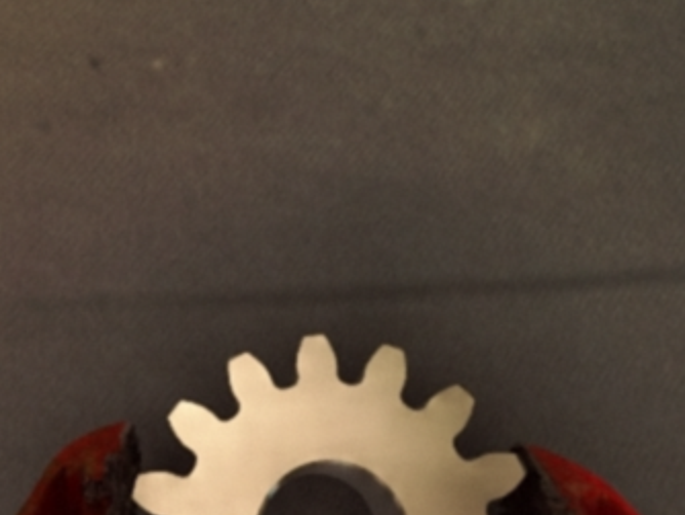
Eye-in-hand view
nearer to lens (the spot at (544, 52) / the metal gear at (243, 458))	the metal gear at (243, 458)
the spot at (450, 191)–the metal gear at (243, 458) distance	73 millimeters
distance camera to the spot at (450, 191)	144 millimeters
the spot at (259, 275) distance from lens	135 millimeters
estimated depth of the spot at (683, 173)	152 millimeters
which nearer the spot at (591, 431) vs the spot at (400, 499)	the spot at (400, 499)
the spot at (99, 70) distance from viewpoint	139 millimeters
